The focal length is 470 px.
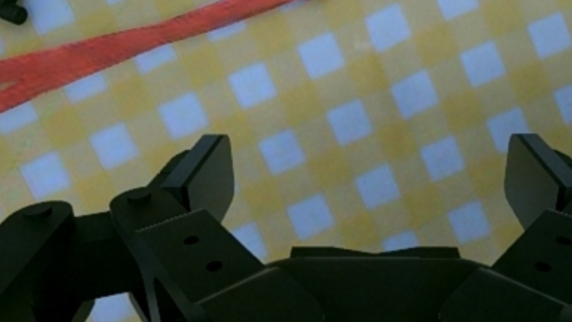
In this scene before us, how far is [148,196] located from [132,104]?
0.275 meters

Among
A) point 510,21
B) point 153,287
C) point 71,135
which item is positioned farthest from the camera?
point 71,135

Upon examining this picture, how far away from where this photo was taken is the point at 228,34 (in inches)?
13.84

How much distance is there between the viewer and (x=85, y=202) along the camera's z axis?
37.8 cm

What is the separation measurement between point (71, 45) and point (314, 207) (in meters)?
0.211

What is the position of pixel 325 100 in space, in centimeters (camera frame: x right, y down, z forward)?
(3.0, -4.6, 35.1)

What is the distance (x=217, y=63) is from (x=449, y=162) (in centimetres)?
18.9

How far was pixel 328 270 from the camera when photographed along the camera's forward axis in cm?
8.2

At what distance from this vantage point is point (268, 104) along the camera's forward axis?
14.00 inches

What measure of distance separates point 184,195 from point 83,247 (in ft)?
0.074

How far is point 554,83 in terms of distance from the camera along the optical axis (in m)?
0.333

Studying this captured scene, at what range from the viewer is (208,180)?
130mm

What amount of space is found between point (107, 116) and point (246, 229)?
13.1 centimetres

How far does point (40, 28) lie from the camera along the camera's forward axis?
0.364 meters

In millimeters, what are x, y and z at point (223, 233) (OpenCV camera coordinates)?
(-10, 12, 84)

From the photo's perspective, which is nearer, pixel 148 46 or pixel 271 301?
pixel 271 301

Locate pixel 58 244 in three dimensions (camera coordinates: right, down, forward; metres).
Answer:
(-0.043, 0.016, 0.101)

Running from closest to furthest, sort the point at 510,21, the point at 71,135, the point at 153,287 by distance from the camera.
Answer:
the point at 153,287, the point at 510,21, the point at 71,135

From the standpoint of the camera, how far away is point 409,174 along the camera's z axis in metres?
0.353

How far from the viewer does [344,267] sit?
0.082 m

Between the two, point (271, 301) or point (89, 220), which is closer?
point (271, 301)

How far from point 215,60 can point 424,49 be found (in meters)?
0.155
